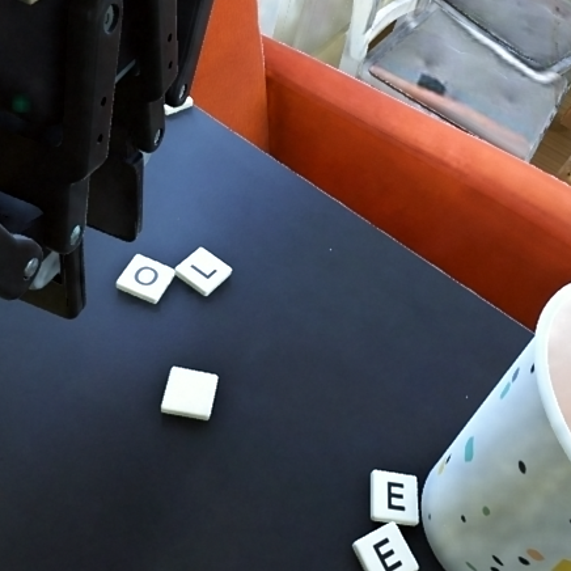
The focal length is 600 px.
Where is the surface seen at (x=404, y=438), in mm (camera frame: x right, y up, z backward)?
(51, -66, -256)

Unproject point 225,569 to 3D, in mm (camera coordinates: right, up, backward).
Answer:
(-20, -99, -211)

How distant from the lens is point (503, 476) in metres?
0.172

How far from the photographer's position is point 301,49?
1613mm

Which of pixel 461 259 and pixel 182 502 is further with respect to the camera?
pixel 461 259

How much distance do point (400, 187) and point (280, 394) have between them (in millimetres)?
641

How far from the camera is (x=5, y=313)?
251mm

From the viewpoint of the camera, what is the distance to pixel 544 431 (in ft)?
0.495

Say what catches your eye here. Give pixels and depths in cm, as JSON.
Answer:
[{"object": "blank white tile", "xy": [181, 397], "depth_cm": 24.0}]

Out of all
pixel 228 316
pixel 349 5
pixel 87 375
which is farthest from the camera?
pixel 349 5

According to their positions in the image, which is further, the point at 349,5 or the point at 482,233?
the point at 349,5

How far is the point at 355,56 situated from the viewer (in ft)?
3.937

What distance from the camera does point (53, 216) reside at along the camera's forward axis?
0.482ft

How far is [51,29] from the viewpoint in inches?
4.51

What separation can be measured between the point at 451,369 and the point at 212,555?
5.40 inches

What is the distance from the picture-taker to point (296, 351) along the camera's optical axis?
0.885ft

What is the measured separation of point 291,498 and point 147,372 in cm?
7.6

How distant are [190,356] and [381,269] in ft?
0.369
